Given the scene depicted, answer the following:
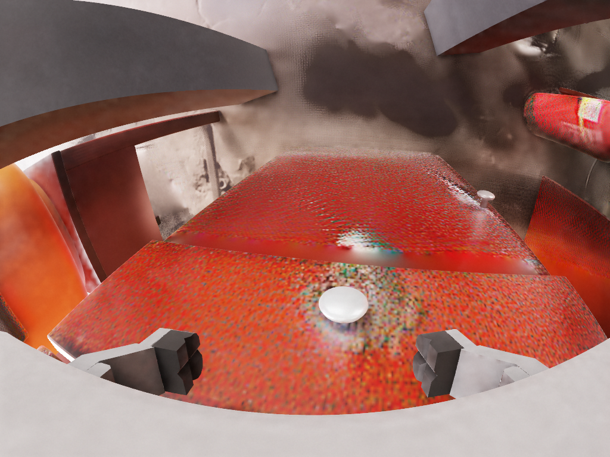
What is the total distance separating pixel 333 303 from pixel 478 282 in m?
0.12

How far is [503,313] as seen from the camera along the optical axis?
5.55 inches

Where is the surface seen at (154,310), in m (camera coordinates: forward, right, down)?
(0.157, -0.102, 0.056)

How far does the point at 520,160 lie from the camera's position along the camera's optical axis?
0.64 m

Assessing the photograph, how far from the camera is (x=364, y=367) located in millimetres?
122

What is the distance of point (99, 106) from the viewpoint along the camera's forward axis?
0.708 ft

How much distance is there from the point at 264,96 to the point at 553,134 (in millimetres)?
848

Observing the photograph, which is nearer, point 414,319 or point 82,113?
point 414,319

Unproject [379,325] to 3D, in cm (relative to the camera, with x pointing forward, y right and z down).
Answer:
(14.7, 4.4, 5.7)

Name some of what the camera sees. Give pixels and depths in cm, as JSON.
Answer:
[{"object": "red fire extinguisher", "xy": [541, 118], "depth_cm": 48.4}]

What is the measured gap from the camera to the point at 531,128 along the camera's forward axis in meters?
0.57

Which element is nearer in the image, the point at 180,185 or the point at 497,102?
the point at 497,102

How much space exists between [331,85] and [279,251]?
0.63 m

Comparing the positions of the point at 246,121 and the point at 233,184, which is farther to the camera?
the point at 233,184

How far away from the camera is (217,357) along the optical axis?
0.13 metres

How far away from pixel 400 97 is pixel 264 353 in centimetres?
75.5

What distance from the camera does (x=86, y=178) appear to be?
371mm

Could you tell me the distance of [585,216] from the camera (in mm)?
430
